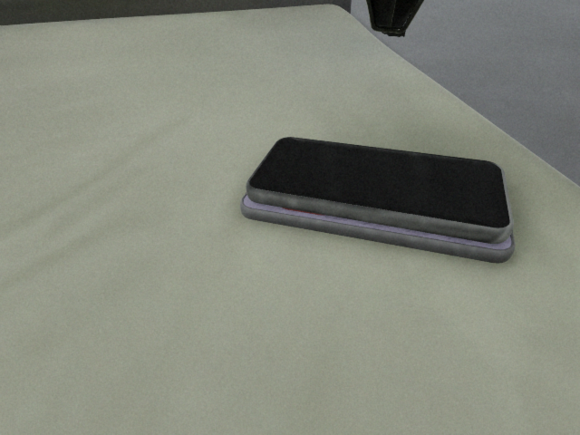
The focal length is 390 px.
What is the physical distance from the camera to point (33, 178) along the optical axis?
0.296 meters

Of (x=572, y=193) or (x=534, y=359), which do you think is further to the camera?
(x=572, y=193)

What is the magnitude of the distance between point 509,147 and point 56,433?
341 millimetres

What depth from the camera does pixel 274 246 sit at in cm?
22.6

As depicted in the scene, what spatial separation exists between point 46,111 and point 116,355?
0.333m

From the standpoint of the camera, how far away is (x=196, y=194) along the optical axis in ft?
0.889

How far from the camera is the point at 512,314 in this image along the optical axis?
0.185m

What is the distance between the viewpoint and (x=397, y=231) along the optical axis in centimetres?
22.2

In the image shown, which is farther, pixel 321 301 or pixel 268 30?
pixel 268 30

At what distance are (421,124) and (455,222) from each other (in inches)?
6.51

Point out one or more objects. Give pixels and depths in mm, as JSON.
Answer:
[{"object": "lavender phone", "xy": [384, 235], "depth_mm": 222}, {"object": "black phone", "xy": [341, 176], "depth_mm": 249}]

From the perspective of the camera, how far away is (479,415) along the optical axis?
0.489 feet

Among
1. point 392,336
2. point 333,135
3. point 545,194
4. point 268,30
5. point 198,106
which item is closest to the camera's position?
point 392,336

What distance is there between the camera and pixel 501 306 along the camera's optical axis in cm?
18.8

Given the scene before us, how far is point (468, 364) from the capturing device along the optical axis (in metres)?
0.165

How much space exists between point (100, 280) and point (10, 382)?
0.060 metres

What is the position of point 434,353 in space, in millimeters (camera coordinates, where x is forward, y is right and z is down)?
(170, 63, 59)

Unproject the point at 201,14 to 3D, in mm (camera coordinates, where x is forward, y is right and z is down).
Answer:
(680, -154, -354)
